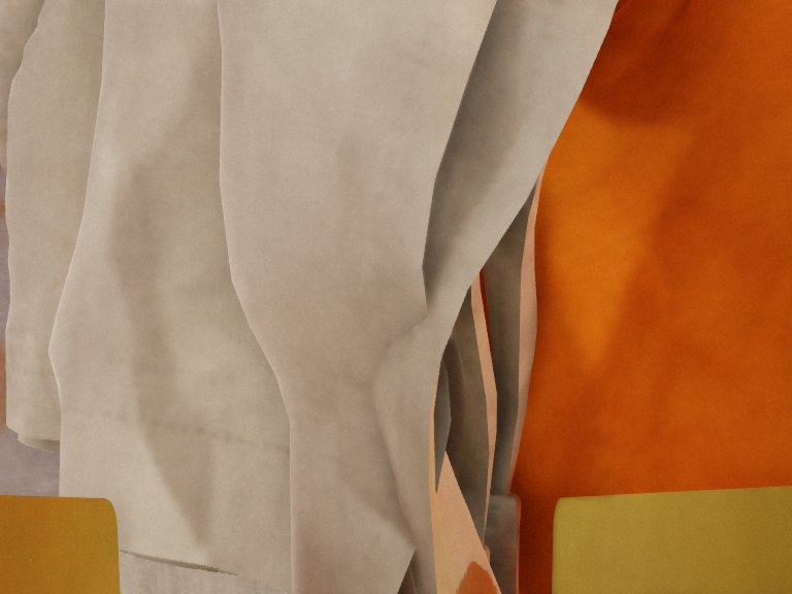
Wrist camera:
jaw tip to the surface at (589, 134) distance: 7 cm.
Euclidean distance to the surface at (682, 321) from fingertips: 6 cm.
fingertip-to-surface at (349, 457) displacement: Right: 0 cm, up: 1 cm, forward: 1 cm.
